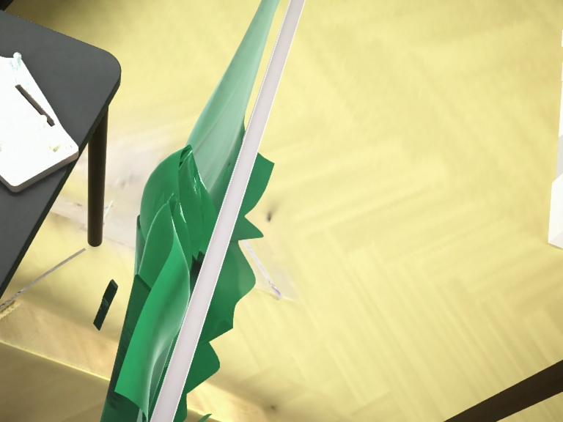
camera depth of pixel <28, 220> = 1072 millimeters
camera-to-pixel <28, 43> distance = 1235 millimeters
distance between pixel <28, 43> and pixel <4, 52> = 45 millimeters
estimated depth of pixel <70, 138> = 1137 millimeters
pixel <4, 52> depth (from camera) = 1214 millimeters
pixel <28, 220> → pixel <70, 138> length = 157 millimeters
